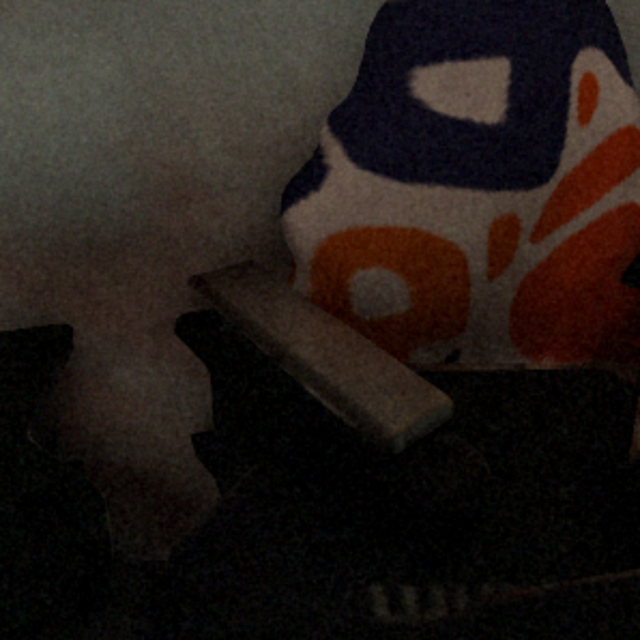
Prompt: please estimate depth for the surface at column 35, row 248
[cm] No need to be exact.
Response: 10 centimeters

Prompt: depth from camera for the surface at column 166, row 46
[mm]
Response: 89 millimeters

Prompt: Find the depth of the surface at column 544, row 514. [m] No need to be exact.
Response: 0.08 meters

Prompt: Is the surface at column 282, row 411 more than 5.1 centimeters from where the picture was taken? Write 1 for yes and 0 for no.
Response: 1

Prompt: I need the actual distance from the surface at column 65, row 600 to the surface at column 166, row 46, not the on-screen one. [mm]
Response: 64 millimeters

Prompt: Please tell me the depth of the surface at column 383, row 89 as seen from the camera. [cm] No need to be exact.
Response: 10 centimeters

